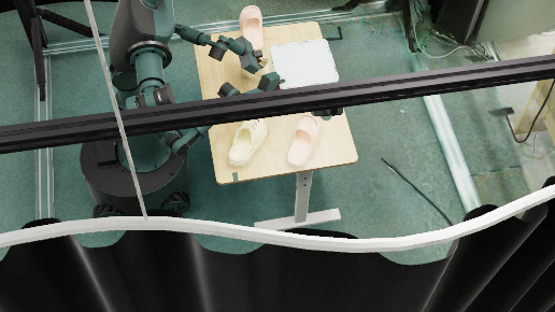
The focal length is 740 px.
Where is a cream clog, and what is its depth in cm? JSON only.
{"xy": [247, 138], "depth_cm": 312.4}
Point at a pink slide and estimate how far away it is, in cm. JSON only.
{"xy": [306, 138], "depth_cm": 314.8}
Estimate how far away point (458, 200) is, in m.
3.77
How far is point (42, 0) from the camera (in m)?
4.28
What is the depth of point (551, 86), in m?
3.47
